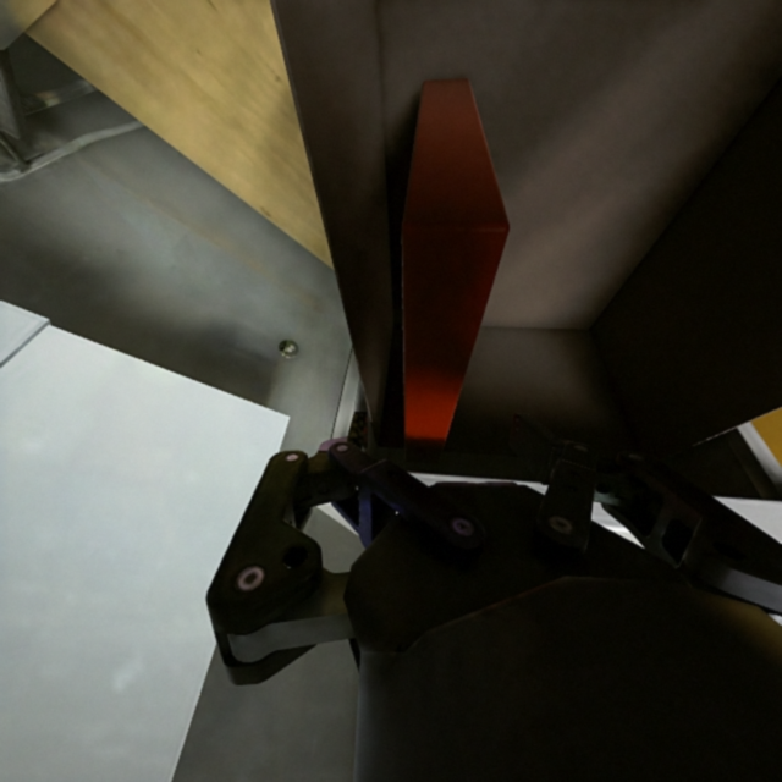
(1) Determine whether the spot at pixel (546,175) is within 0.5 m of the end-effector fingertips. Write 1 for yes and 0 for no.
Solution: 1
(2) Does the spot at pixel (565,359) appear on the left or right relative to the tool tip? Tell me briefly.
Solution: Looks like right.
(3) Sideways distance, fingertips to the spot at pixel (759,357)? Tell me briefly.
Solution: It's 0.267 m right.
